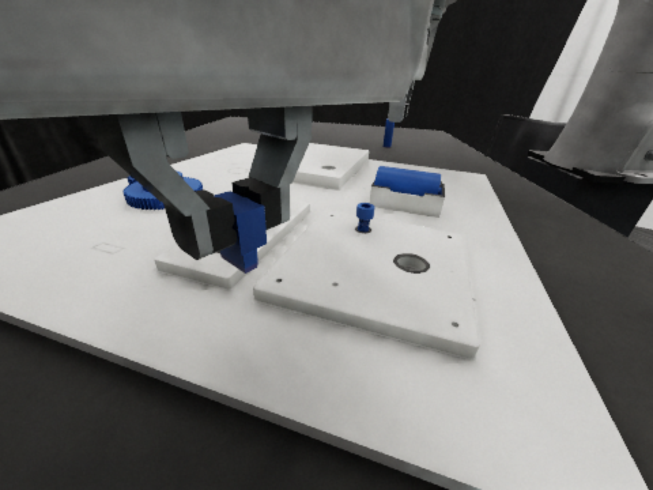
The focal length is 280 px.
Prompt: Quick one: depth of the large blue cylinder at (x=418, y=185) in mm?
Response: 248

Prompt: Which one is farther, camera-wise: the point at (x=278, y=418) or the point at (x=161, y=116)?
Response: point at (x=278, y=418)

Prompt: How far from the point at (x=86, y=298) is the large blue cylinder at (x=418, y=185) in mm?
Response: 241

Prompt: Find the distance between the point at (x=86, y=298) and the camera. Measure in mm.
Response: 149

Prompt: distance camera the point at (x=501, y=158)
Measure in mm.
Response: 1407

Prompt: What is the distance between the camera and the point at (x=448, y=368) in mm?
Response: 118

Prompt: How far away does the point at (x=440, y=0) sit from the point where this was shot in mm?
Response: 286

